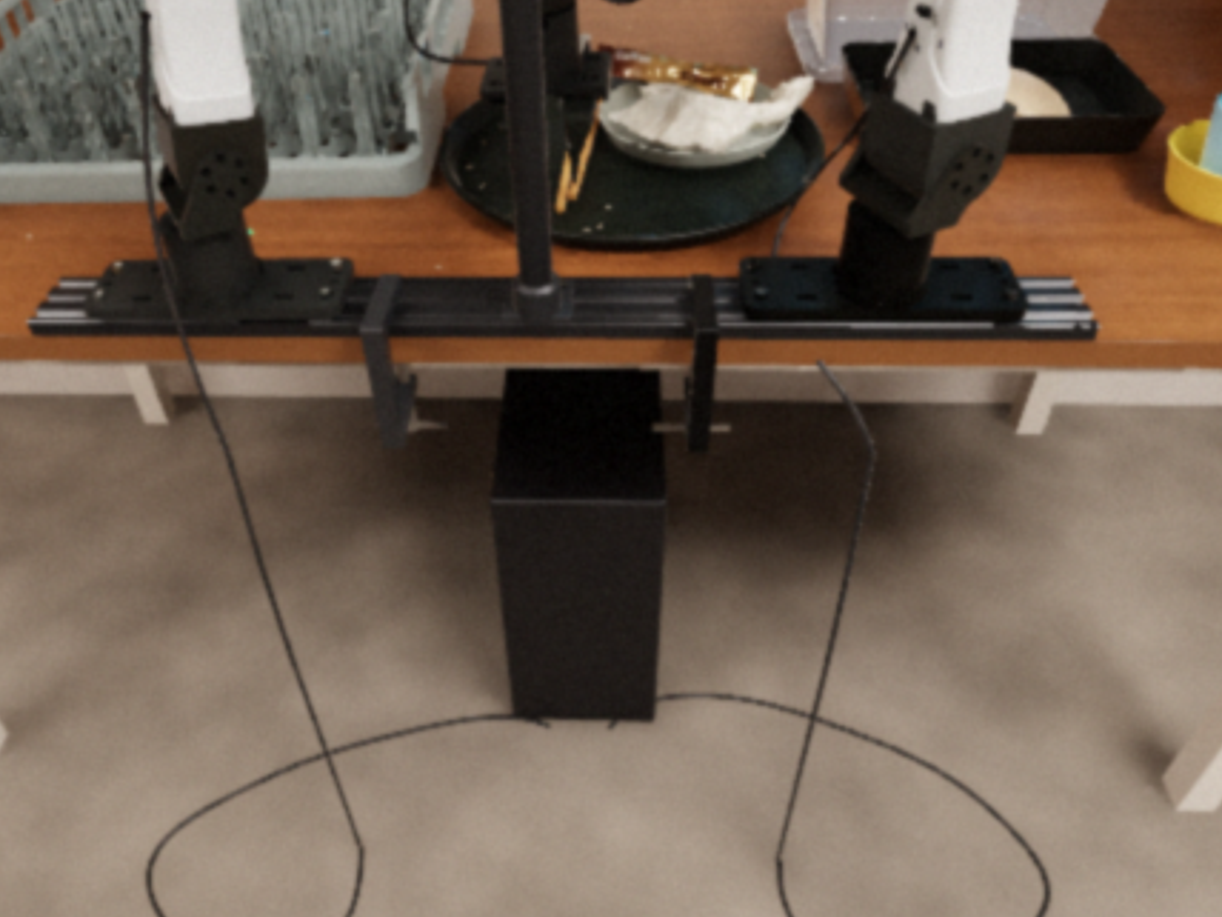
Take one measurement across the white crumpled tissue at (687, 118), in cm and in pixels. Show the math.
Physical span ≈ 17.1 cm
Endpoints: (611, 121), (790, 114)
Span in pixels = √((790 − 611)² + (121 − 114)²) = 179 px
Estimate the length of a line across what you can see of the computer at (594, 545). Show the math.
Physical span ≈ 18.8 cm
Endpoints: (493, 545), (664, 545)
Span in pixels = 664 − 493 = 171 px
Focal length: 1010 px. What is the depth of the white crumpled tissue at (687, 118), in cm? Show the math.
Depth = focal length × physical span ÷ span in pixels = 1010 × 17.1 ÷ 179 = 96.5 cm
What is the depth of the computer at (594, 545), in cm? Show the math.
Depth = focal length × physical span ÷ span in pixels = 1010 × 18.8 ÷ 171 = 111.0 cm
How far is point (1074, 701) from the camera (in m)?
1.331
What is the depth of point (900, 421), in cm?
175.7
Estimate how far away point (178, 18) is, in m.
0.639
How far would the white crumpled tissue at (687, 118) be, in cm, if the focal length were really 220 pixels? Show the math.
Depth = focal length × physical span ÷ span in pixels = 220 × 17.1 ÷ 179 = 21.0 cm
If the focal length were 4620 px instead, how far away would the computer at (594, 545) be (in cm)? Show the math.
Depth = focal length × physical span ÷ span in pixels = 4620 × 18.8 ÷ 171 = 507.9 cm
